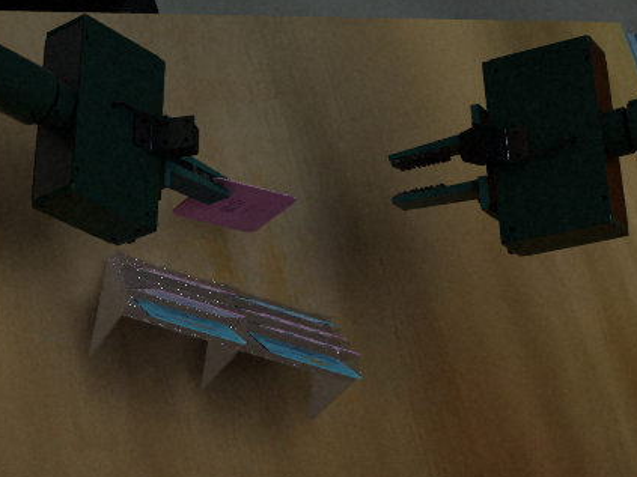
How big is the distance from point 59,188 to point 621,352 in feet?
2.11

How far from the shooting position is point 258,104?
1.51 m

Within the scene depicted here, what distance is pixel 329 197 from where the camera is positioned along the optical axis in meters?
1.49

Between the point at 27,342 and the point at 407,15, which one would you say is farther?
the point at 407,15

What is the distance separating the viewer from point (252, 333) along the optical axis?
1.29m

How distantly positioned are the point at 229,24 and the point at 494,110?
15.43 inches

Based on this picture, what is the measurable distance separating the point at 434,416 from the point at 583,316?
0.22m

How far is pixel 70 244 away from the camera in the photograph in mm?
1355

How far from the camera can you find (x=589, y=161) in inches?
46.82

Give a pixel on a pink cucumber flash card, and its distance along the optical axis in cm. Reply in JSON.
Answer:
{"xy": [255, 203], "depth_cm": 132.9}

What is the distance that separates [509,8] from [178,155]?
1.68m

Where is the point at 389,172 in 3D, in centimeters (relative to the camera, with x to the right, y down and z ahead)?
(6.8, -6.4, 153.8)

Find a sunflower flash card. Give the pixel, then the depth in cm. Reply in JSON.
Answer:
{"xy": [307, 354], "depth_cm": 127.8}

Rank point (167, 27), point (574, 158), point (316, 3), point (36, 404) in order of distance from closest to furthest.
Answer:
point (574, 158) → point (36, 404) → point (167, 27) → point (316, 3)

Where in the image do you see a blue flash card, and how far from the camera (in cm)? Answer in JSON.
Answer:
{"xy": [216, 328], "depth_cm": 124.0}

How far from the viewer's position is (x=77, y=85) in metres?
1.18

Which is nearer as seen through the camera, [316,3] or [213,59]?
[213,59]

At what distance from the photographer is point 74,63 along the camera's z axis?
1192 mm

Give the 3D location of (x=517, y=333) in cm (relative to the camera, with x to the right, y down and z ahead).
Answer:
(18.8, 9.0, 151.1)

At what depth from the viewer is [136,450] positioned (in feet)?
4.24
